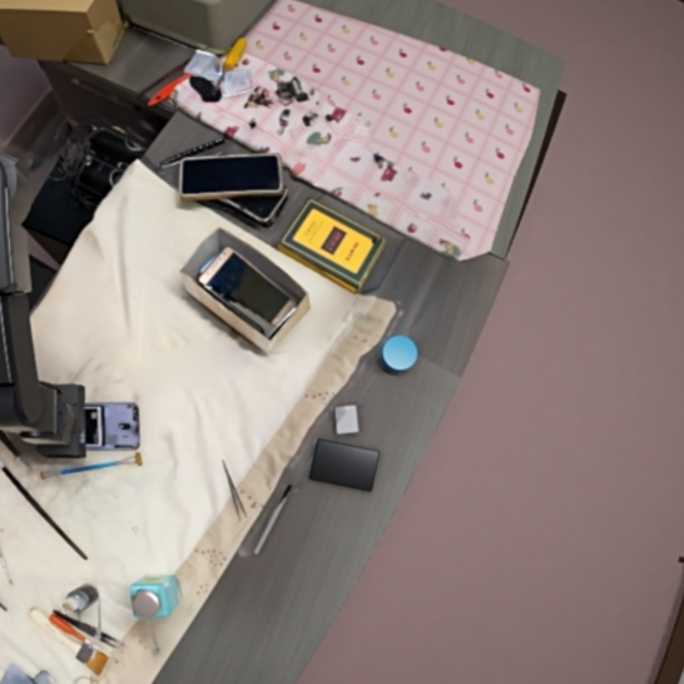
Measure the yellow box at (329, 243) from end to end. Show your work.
Physical span ≈ 15.4 cm
Edges: (292, 222), (371, 267)
Span in pixels = √((371 - 292)² + (267 - 222)²) = 91 px
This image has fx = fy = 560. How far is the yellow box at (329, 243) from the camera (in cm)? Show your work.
Depth = focal length × physical span / span in pixels = 560 × 15.4 / 91 = 94.8 cm
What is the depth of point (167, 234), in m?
0.952
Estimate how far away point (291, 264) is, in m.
0.946
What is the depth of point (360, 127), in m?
1.051
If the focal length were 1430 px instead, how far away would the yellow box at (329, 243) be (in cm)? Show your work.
Depth = focal length × physical span / span in pixels = 1430 × 15.4 / 91 = 242.0 cm
